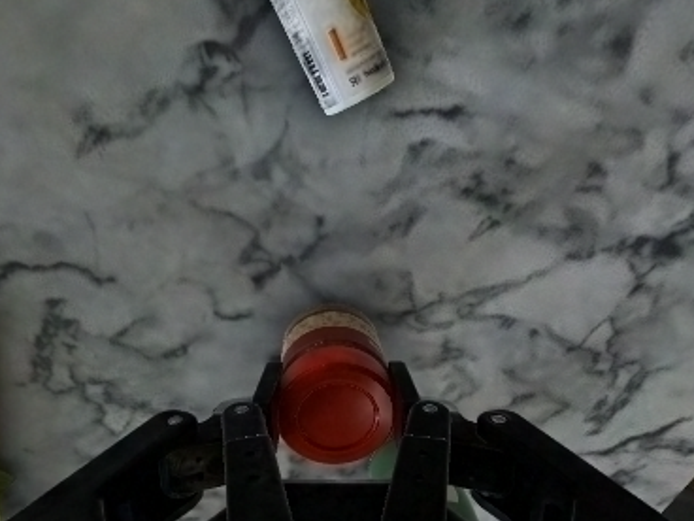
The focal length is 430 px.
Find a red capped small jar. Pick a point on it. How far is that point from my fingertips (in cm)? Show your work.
Where the fingertips would meet: at (335, 383), depth ≈ 17.8 cm
Red capped small jar: at (338, 329), depth ≈ 17.0 cm
Ahead = object depth - fingertip depth = 17.0 - 17.8 = -0.8 cm
Right of the fingertips ≈ 0.1 cm
Down from the fingertips ≈ -2.2 cm
Total distance = √(ahead² + right² + down²) = √((-0.8)² + 0.1² + (-2.2)²) = 2.3 cm
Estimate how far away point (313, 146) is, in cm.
18.0
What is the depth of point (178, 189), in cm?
18.3
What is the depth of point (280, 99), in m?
0.172
